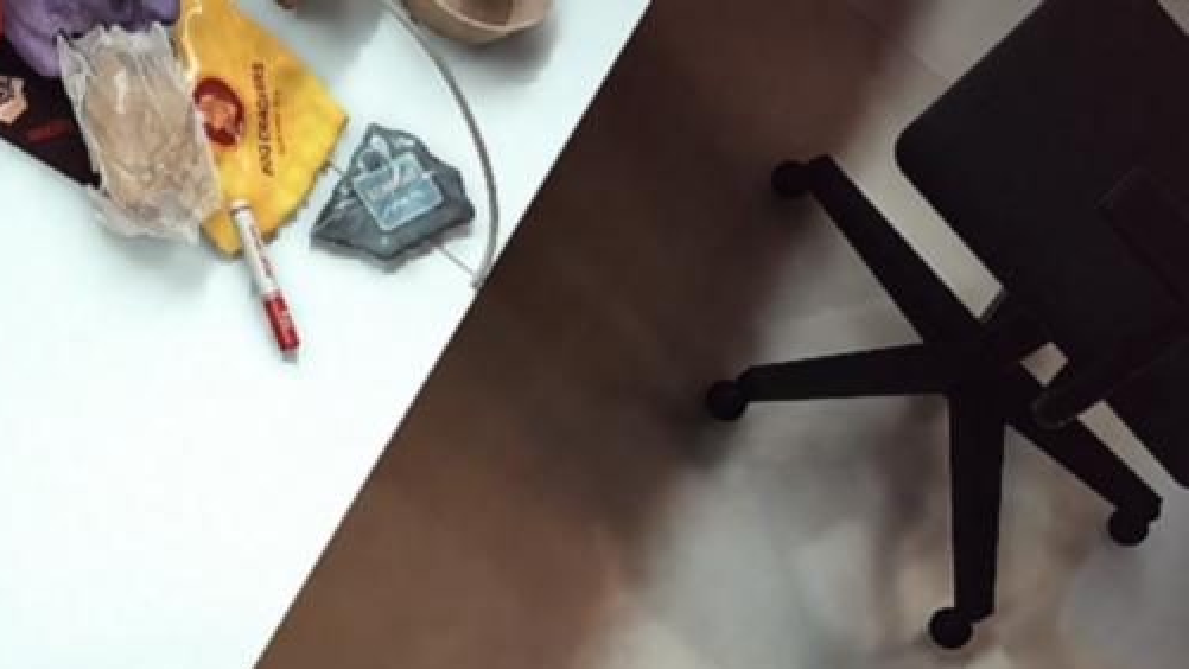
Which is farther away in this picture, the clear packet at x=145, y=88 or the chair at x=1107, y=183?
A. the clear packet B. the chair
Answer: B. the chair
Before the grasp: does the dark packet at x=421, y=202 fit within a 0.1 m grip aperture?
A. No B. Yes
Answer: B. Yes
